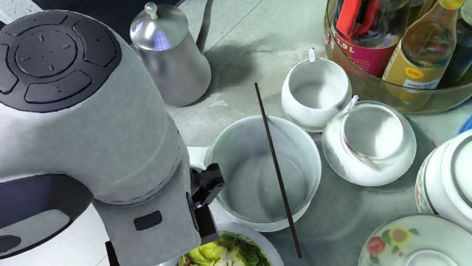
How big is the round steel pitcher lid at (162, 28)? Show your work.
True span ≈ 8.5 cm
Edges: (131, 25), (187, 32)
Span in the image = √((187 − 131)² + (32 − 25)²) = 56 px
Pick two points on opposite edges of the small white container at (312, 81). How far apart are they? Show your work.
True span ≈ 9.7 cm
Edges: (289, 71), (339, 112)
Span in the image = √((339 − 289)² + (112 − 71)²) = 65 px
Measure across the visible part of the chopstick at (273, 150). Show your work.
True span ≈ 25.0 cm
Edges: (256, 82), (300, 258)
Span in the image = √((300 − 256)² + (258 − 82)²) = 181 px
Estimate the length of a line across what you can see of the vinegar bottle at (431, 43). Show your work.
True span ≈ 6.6 cm
Edges: (406, 31), (452, 54)
Span in the image = √((452 − 406)² + (54 − 31)²) = 51 px
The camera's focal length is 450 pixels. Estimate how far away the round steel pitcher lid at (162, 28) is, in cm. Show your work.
Distance = focal length × true span / span in the image = 450 × 8.5 / 56 = 68.3 cm
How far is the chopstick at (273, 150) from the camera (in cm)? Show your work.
Distance = focal length × true span / span in the image = 450 × 25.0 / 181 = 62.2 cm
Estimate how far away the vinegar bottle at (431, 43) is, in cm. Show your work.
Distance = focal length × true span / span in the image = 450 × 6.6 / 51 = 58.2 cm
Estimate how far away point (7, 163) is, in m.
0.247
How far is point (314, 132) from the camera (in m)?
0.724
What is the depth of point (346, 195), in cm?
67.7
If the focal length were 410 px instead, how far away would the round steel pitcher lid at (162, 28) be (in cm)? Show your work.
Distance = focal length × true span / span in the image = 410 × 8.5 / 56 = 62.2 cm
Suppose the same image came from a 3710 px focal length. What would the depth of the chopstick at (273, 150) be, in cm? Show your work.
Distance = focal length × true span / span in the image = 3710 × 25.0 / 181 = 512.4 cm
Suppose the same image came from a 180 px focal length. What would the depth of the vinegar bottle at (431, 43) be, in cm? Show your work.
Distance = focal length × true span / span in the image = 180 × 6.6 / 51 = 23.3 cm
